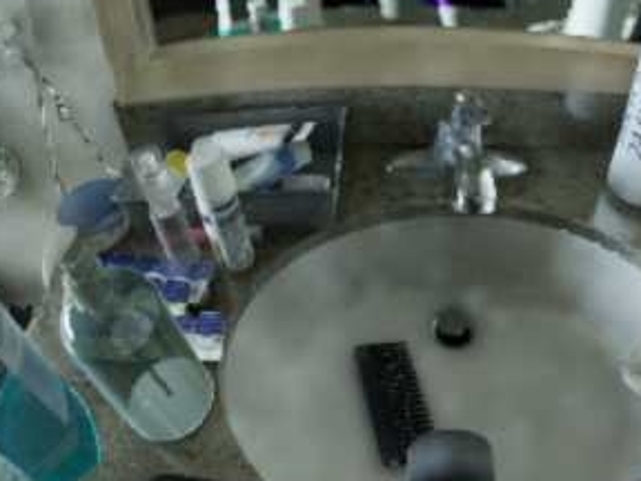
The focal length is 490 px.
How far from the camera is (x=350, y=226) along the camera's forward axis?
496mm

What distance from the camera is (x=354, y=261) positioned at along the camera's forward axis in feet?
1.754

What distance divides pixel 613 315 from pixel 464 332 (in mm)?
178

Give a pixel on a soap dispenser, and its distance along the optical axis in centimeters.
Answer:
(161, 393), 29.6 centimeters

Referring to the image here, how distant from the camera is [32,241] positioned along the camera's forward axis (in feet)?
2.648

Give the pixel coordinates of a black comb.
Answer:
(377, 399)

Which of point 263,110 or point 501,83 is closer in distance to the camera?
point 501,83

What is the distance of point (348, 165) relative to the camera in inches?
21.97

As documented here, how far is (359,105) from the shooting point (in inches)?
21.47

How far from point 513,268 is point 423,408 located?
0.195m

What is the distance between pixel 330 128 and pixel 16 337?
39.7cm

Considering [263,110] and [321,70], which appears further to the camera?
[263,110]

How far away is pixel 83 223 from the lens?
1.524 ft

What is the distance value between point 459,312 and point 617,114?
31.1 centimetres

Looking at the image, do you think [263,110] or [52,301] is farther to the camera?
[263,110]

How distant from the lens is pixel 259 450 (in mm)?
373

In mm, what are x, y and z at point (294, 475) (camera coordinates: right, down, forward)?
(-27, 194, 379)

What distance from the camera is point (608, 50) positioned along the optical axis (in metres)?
0.446

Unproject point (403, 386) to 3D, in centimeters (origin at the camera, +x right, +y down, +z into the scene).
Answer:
(8.4, 15.3, 49.3)

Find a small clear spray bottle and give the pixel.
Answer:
[165,217]
